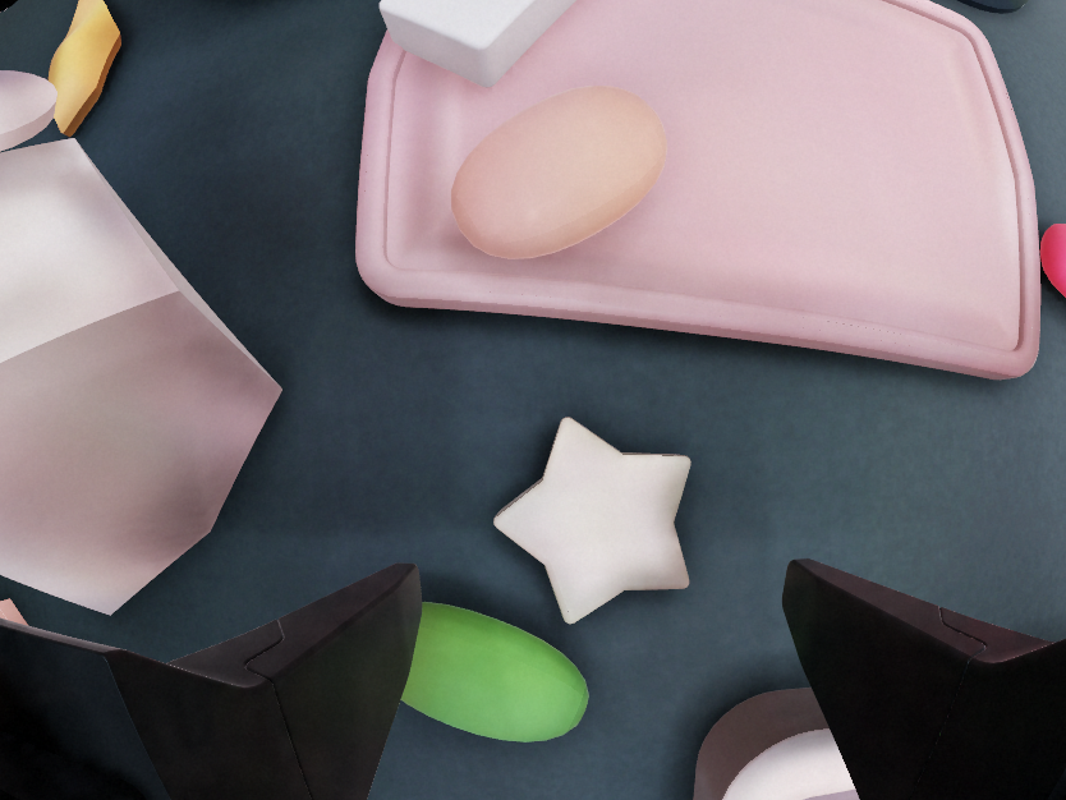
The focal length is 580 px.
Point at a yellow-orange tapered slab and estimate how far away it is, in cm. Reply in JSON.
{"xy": [97, 27], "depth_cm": 14.4}
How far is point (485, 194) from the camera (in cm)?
12.3
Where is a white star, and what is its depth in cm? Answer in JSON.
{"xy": [614, 501], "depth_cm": 14.7}
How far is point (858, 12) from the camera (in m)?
0.149
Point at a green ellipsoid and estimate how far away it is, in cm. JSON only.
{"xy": [456, 681], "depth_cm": 13.6}
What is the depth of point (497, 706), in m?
0.136
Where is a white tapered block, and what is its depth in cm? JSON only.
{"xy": [14, 378], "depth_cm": 6.7}
